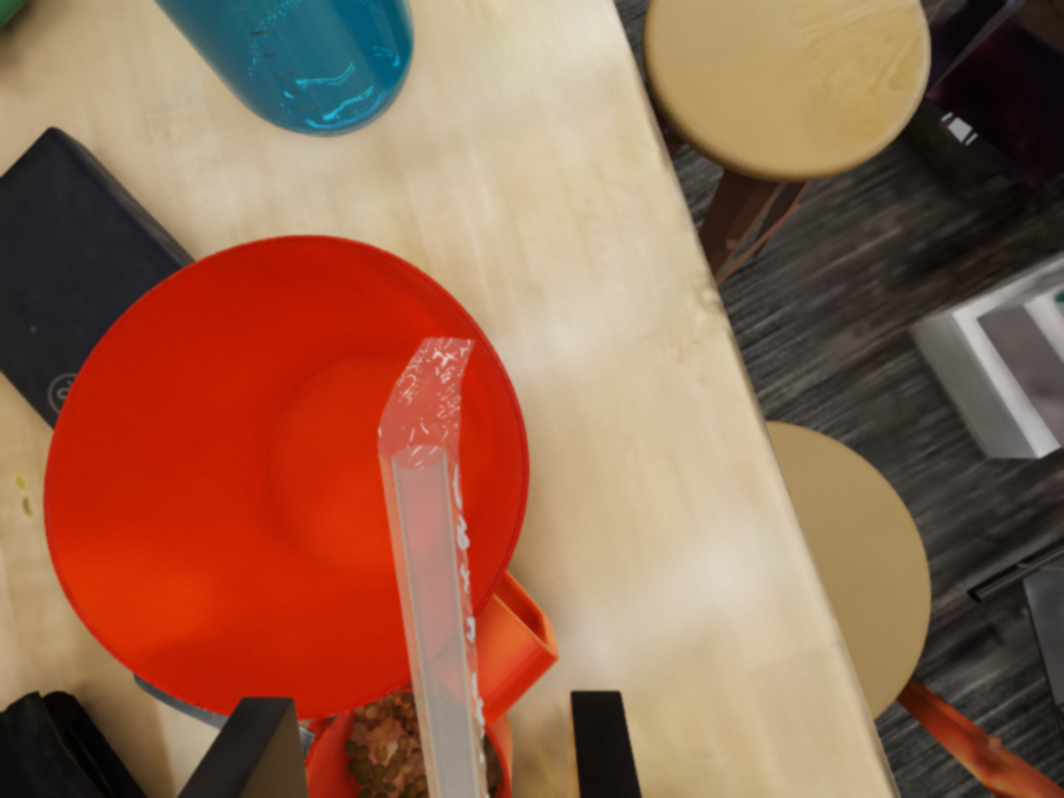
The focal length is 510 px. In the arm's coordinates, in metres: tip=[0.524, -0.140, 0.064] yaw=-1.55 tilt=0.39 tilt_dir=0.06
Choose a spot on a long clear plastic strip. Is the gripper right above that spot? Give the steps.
Long clear plastic strip: at (420, 453)
Spot straight below the gripper: (483, 607)
Gap right in the image ≈ -0.009 m
Gap up in the image ≈ 0.043 m
Image right, in the arm's axes = (cos(yaw), sin(yaw)) = (cos(-1.55), sin(-1.55)) = (0.021, -1.000)
Image up, in the arm's axes = (-sin(yaw), cos(yaw)) = (1.000, 0.021)
Move = gap right × image right + gap up × image up = -0.009 × (0.021, -1.000) + 0.043 × (1.000, 0.021) = (0.043, 0.010) m
New position = tip + move = (0.524, -0.140) + (0.043, 0.010) = (0.567, -0.130) m
Length of the move = √(0.043² + 0.010²) = 0.044 m
Lined up (within 0.02 m)? 0.044 ≥ 0.02, so no
